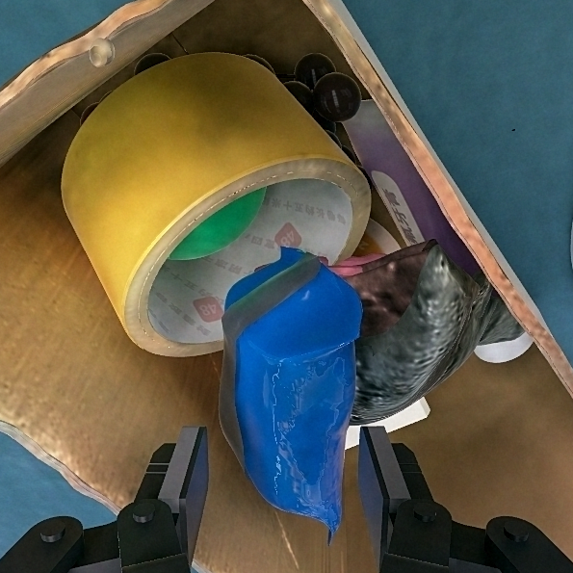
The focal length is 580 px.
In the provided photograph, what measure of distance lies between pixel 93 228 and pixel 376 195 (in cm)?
15.0

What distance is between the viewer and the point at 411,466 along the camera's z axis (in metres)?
0.158

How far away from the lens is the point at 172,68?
0.170 m

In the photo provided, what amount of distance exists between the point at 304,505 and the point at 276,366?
0.218 ft

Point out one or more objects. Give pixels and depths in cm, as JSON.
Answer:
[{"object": "blue packet", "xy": [309, 317], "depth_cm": 16.8}]

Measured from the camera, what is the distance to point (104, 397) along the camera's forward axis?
195 mm

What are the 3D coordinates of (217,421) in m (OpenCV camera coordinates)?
(-0.029, 0.056, 0.241)

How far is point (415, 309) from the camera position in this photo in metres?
0.190

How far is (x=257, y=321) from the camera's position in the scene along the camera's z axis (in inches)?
6.80

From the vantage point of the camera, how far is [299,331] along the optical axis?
0.167 meters

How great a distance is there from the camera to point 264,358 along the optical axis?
169 millimetres

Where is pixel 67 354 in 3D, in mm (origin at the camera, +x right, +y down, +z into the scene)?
(-71, 22, 189)

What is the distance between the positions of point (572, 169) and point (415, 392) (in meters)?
0.146

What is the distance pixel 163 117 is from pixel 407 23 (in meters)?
0.133

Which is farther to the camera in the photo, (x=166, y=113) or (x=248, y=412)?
(x=248, y=412)

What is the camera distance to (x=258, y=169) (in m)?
0.150

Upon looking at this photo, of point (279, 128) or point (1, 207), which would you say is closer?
point (279, 128)

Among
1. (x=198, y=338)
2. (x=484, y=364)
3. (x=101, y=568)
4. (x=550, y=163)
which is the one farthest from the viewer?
(x=484, y=364)
